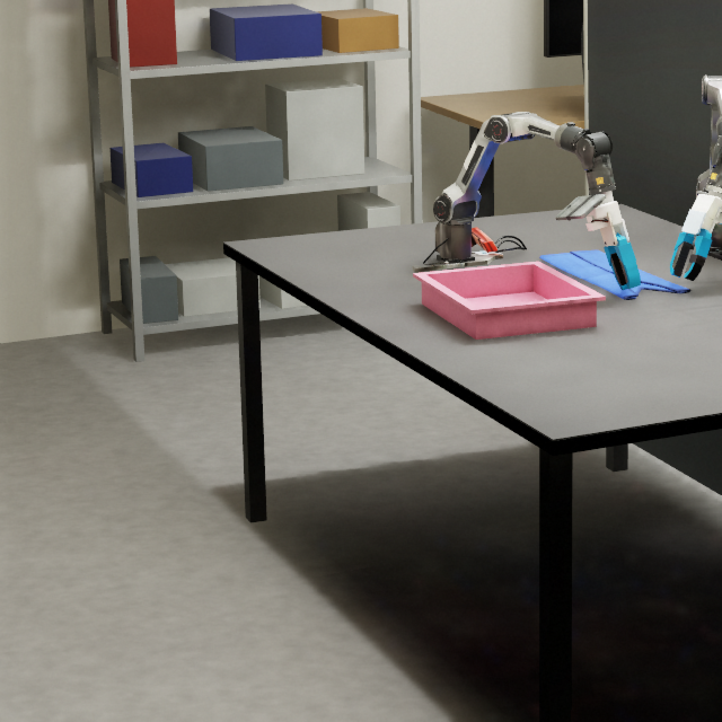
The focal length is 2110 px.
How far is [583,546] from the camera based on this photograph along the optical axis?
17.047 ft

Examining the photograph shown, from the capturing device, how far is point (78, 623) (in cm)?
479.5

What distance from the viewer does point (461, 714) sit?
4285 millimetres

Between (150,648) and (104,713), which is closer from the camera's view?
(104,713)

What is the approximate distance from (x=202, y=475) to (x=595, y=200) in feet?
5.561

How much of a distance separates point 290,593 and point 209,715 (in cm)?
67.2

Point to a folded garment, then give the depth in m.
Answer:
[580,265], 4.912 m

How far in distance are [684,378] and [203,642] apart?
130.3cm

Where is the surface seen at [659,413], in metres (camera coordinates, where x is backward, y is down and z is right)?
(-3.806, 0.094, 0.537)

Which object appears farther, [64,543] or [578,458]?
[578,458]

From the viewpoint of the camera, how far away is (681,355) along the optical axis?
13.697 ft

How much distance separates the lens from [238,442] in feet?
19.910

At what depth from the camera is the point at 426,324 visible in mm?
4459

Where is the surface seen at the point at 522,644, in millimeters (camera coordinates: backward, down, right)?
(-4621, 620, 354)

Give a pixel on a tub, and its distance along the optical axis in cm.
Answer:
(469, 295), 465.1 cm

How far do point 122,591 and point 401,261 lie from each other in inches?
40.27

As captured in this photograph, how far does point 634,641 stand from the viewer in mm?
4625

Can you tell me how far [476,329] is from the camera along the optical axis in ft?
14.177

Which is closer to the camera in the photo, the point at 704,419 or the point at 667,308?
the point at 704,419
